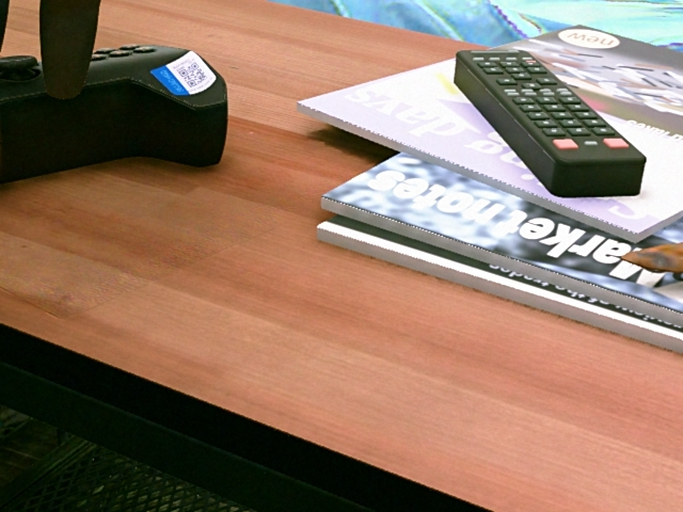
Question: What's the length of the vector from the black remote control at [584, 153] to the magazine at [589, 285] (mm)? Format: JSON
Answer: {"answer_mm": 84}

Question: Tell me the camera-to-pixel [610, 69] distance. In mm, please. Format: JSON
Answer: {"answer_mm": 684}

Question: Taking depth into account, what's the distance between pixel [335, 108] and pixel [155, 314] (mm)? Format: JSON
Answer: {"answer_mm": 201}

